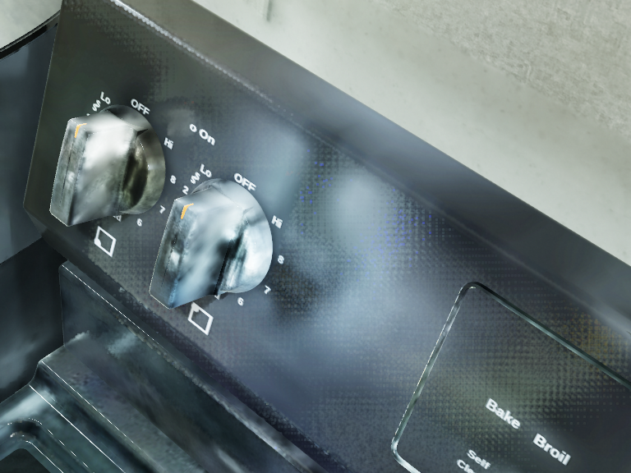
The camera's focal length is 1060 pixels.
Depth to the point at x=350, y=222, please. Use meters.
About 0.458m.

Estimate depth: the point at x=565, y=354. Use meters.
Close to 0.410m.

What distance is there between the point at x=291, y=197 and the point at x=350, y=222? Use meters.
About 0.033m, straight-line.

